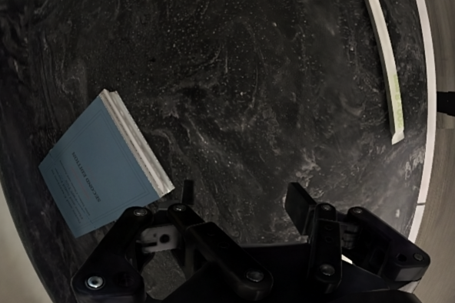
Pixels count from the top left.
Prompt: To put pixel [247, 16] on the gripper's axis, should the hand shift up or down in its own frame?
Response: up

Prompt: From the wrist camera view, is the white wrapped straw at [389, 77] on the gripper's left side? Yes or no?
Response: no

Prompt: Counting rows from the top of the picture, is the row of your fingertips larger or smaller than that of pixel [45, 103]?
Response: larger

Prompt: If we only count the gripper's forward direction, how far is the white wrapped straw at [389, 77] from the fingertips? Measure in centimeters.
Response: roughly 3.4 centimeters

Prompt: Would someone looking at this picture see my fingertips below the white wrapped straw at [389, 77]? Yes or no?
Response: yes

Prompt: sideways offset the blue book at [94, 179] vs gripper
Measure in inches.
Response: left 7.1 inches

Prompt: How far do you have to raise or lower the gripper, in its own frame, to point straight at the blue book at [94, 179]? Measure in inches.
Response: down 2.3 inches

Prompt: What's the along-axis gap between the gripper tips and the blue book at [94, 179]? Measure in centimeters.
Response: roughly 14.9 centimeters

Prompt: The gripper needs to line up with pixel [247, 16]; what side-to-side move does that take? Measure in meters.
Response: right 0.022 meters

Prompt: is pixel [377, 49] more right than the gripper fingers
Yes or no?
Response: yes

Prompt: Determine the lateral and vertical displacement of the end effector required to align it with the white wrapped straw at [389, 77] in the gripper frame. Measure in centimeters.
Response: right 15.5 centimeters; up 9.0 centimeters

